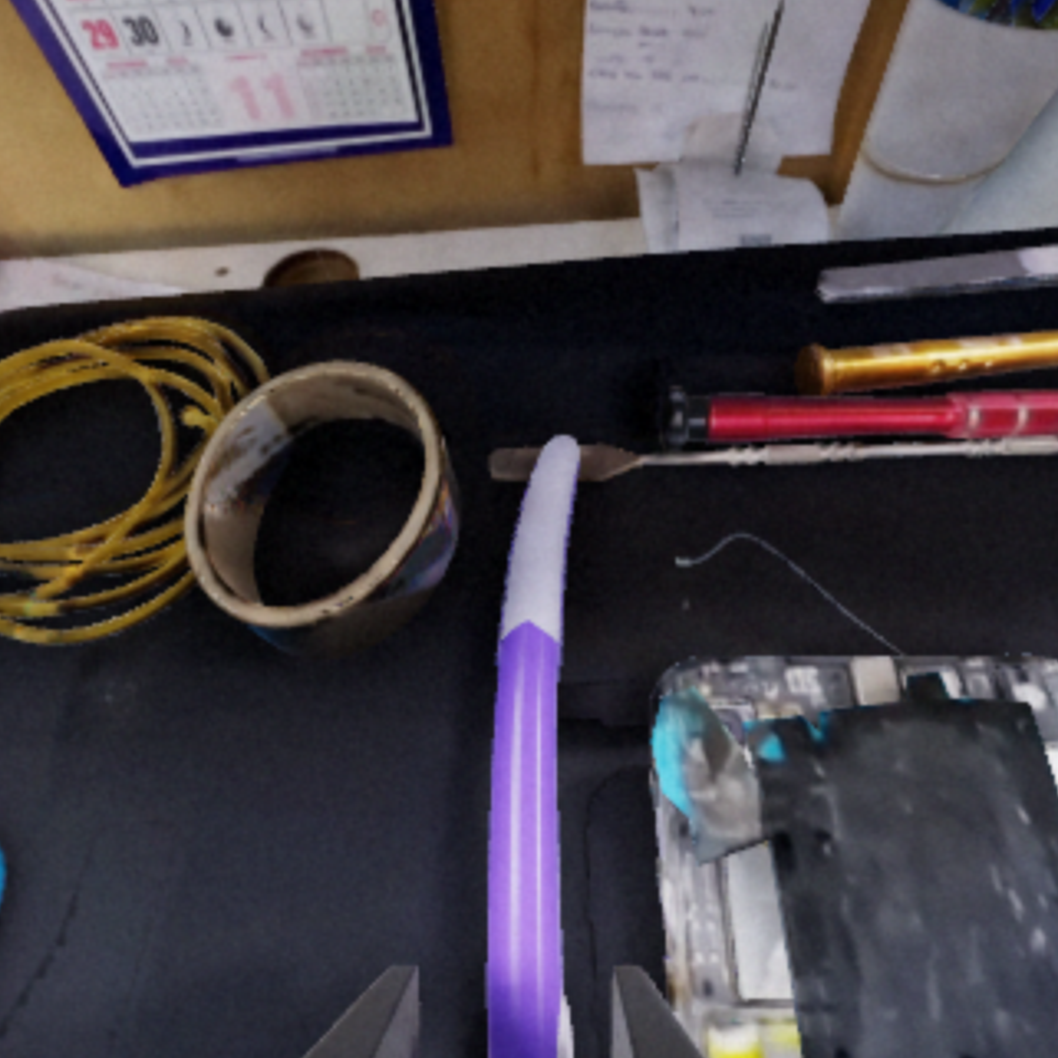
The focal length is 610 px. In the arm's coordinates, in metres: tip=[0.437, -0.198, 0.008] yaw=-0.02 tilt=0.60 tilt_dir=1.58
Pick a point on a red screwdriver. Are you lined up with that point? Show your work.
Red screwdriver: pixel (739, 420)
Going straight down, the gripper lands at: (519, 1002)
Offset right in the image ≈ 0.039 m
Offset up in the image ≈ 0.088 m
Image right, in the arm's axes = (cos(yaw), sin(yaw)) = (cos(-0.02), sin(-0.02)) = (1.000, -0.020)
Image up, in the arm's axes = (-sin(yaw), cos(yaw)) = (0.020, 1.000)
Move = offset right × image right + offset up × image up = 0.039 × (1.000, -0.020) + 0.088 × (0.020, 1.000) = (0.041, 0.087) m
New position = tip + move = (0.437, -0.198) + (0.041, 0.087) = (0.478, -0.111) m
Length of the move = √(0.041² + 0.087²) = 0.096 m
Lined up (within 0.02 m)? 0.096 ≥ 0.02, so no
